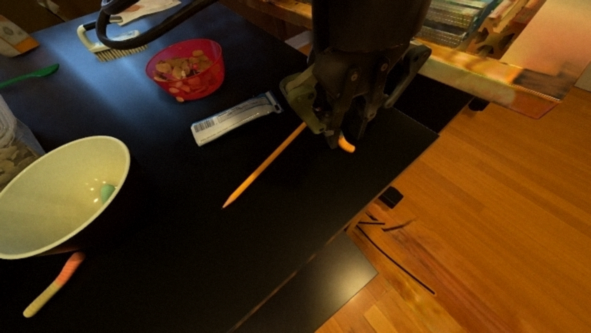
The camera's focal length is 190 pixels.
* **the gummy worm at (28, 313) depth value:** 166 millimetres
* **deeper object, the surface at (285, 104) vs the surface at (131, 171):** The surface at (285, 104)
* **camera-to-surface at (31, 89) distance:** 384 millimetres
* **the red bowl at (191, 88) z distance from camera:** 287 millimetres
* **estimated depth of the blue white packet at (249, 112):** 266 millimetres
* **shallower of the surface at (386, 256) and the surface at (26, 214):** The surface at (26, 214)
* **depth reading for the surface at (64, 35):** 519 millimetres
